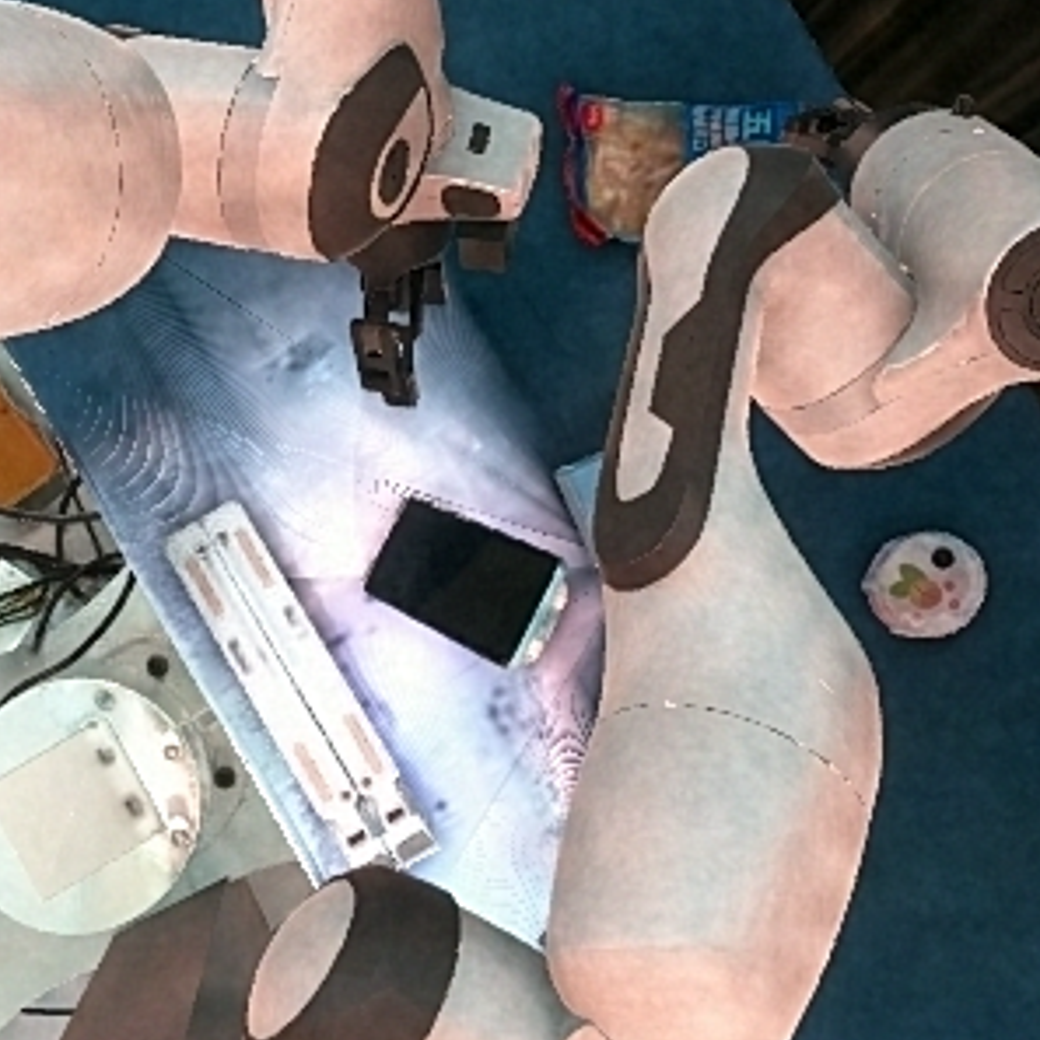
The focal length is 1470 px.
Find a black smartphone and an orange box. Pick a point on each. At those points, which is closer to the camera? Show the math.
Black smartphone: pixel (439, 565), depth ≈ 95.3 cm
Orange box: pixel (19, 474), depth ≈ 175.4 cm
Depths: 95.3 < 175.4
Answer: black smartphone
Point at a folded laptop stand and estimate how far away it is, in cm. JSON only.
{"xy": [379, 807], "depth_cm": 99.0}
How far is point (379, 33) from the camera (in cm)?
68.7
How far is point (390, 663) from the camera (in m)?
1.015
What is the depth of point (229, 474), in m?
1.029
